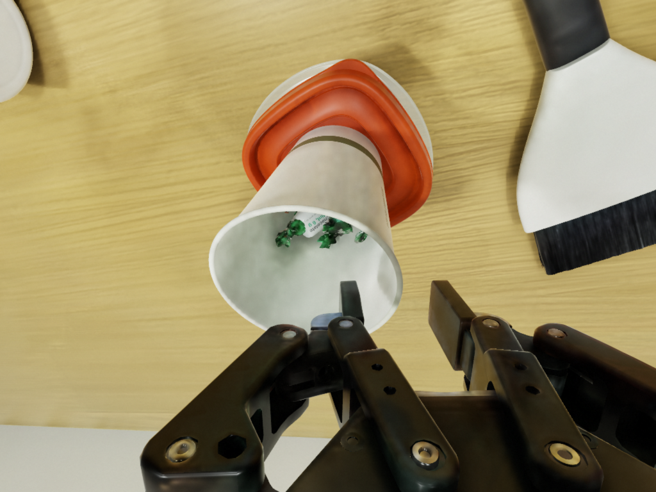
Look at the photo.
the spot at pixel (649, 372) z-depth	10 cm
spatial distance the spot at pixel (500, 143) to the spot at pixel (25, 176)	47 cm
camera-nearest of the spot at pixel (25, 176) and the spot at pixel (376, 10)	the spot at pixel (376, 10)
